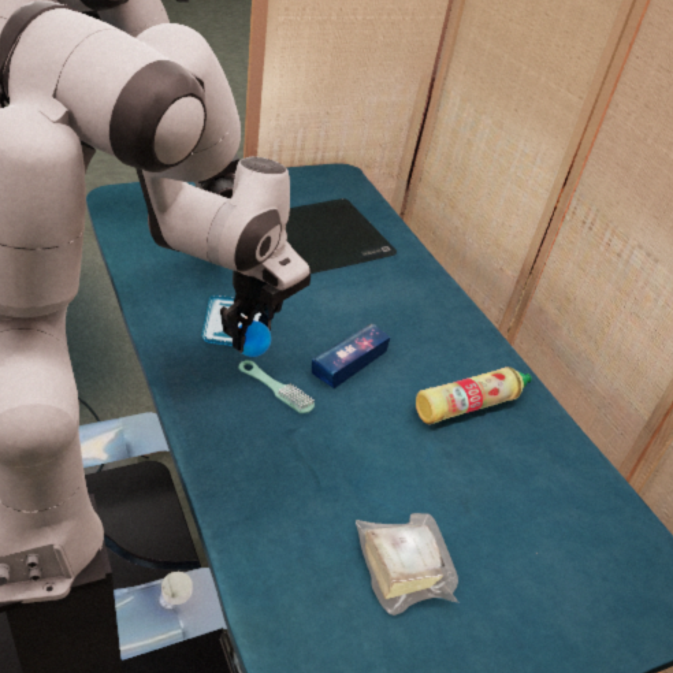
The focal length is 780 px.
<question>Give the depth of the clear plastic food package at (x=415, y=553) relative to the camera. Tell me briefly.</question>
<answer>Somewhere near 1.1 meters.</answer>
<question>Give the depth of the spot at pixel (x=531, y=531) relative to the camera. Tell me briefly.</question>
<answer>Somewhere near 1.2 meters.</answer>
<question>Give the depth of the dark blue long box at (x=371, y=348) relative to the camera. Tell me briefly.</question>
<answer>Somewhere near 1.4 meters.</answer>
